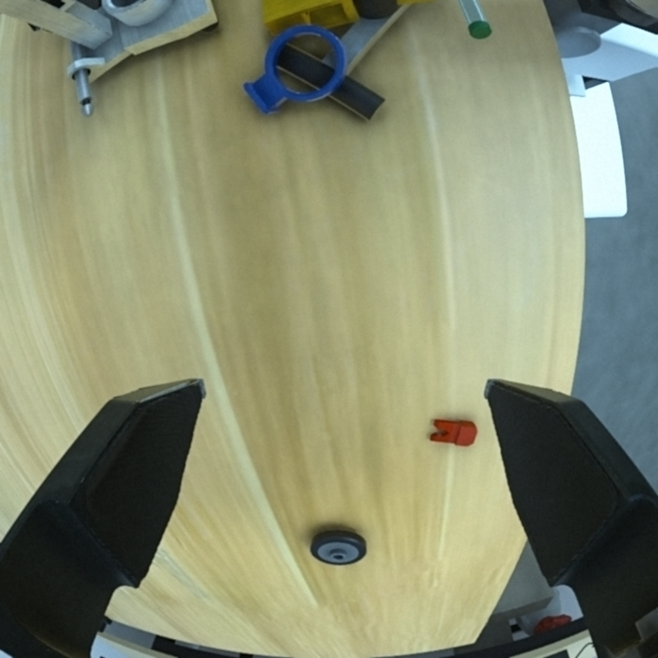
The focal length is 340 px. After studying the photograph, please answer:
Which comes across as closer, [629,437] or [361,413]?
[361,413]

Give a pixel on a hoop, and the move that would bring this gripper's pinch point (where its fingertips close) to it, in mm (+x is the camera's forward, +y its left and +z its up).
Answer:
(272, 86), offset (43, 30, 128)

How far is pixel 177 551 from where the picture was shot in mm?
293

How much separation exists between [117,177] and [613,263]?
4.195 feet

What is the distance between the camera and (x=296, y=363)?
0.649ft

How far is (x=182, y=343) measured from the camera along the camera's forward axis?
0.651 feet

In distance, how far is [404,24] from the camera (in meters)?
0.125

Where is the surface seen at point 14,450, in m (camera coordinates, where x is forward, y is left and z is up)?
(0.271, 0.383, -0.147)

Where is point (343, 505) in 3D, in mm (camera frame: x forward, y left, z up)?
(240, -12, -136)

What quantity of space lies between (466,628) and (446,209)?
0.573 metres

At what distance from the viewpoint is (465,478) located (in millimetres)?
225

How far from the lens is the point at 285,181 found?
0.530 feet

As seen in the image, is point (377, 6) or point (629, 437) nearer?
point (377, 6)

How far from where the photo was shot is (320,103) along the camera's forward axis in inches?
5.74

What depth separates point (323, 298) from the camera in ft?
0.600

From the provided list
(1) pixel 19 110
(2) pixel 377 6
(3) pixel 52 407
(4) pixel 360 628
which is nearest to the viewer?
(2) pixel 377 6

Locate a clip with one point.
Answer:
(467, 430)

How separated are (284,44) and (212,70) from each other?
4.6cm

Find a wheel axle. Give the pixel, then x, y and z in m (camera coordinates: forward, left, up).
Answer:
(83, 98), at (0.120, 0.132, 0.123)

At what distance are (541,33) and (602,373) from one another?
1303 millimetres
